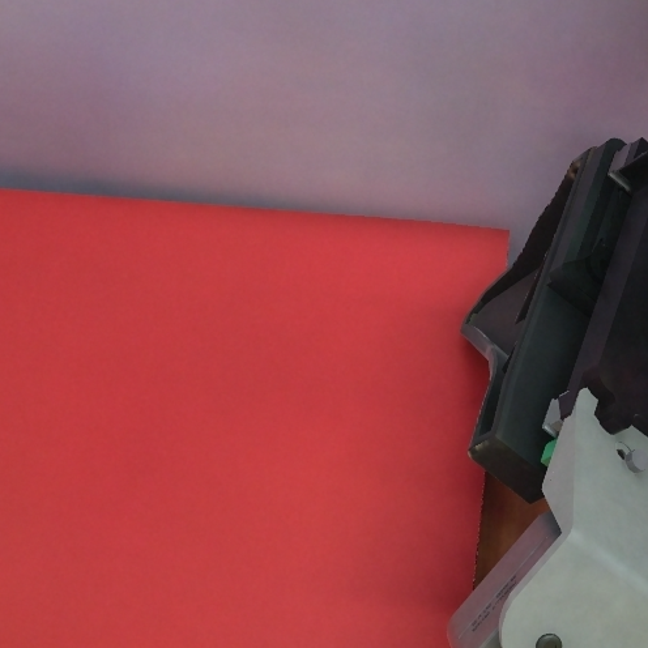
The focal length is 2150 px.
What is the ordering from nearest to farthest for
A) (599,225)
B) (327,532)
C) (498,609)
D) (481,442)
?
(498,609)
(481,442)
(599,225)
(327,532)

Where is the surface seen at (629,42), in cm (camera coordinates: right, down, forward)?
(8.2, -7.5, 57.5)

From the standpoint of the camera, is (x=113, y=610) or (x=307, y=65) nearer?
(x=113, y=610)

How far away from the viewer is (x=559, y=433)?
0.488 meters

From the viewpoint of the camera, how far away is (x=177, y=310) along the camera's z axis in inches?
24.59

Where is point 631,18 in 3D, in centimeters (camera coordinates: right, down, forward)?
(8.1, -8.1, 56.8)

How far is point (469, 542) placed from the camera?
57.0 centimetres

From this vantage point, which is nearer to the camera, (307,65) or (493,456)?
(493,456)

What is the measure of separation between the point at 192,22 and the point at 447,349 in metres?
0.117

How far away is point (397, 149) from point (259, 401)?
8.5cm

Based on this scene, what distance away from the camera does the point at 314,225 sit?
64.5cm

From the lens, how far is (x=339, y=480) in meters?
0.584

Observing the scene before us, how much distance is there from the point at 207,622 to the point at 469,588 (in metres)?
0.069

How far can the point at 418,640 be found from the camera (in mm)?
551

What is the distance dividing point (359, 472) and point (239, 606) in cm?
5.3

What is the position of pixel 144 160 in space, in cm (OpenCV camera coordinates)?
(-5.4, -4.9, 64.6)

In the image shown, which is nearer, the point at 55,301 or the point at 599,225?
the point at 599,225

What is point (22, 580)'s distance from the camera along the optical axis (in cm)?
56.6

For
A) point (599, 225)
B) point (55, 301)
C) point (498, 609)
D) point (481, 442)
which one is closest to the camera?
point (498, 609)

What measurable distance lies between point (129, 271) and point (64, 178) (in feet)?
0.145

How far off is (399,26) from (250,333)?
0.325ft

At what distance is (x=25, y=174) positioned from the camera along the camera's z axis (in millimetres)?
662

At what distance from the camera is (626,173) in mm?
535
